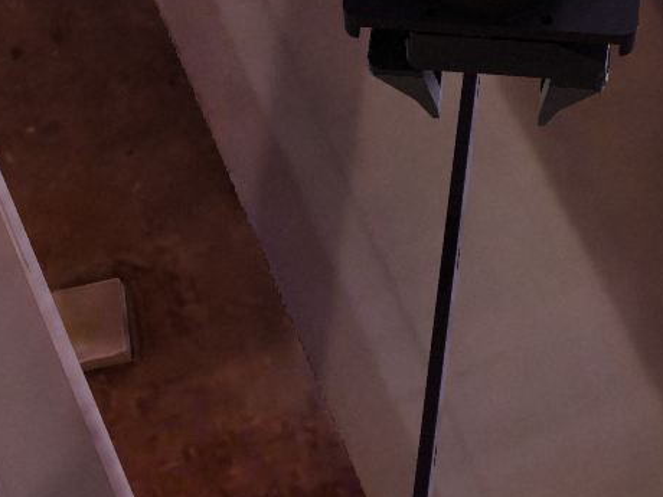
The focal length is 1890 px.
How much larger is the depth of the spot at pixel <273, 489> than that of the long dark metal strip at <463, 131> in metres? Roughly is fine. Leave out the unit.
1.0
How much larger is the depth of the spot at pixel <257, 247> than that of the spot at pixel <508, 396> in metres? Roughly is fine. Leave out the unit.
0.9
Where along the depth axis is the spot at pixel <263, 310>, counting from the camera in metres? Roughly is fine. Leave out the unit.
1.8
